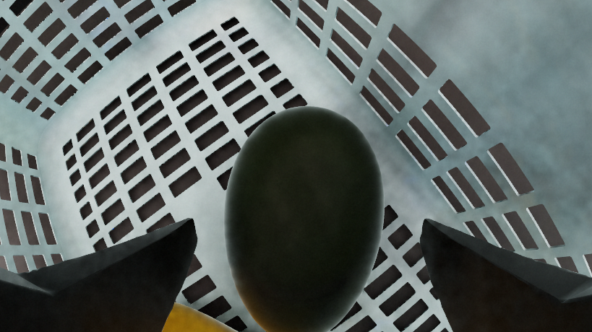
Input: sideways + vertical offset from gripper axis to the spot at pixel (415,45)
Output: right by 78 millimetres, then up by 78 millimetres
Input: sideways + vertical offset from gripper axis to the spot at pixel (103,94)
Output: left by 160 millimetres, then up by 49 millimetres
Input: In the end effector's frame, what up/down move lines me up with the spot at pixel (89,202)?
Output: down by 24 millimetres
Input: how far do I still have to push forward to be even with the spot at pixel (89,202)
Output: 53 millimetres
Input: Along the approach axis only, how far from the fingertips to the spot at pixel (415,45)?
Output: 122 millimetres
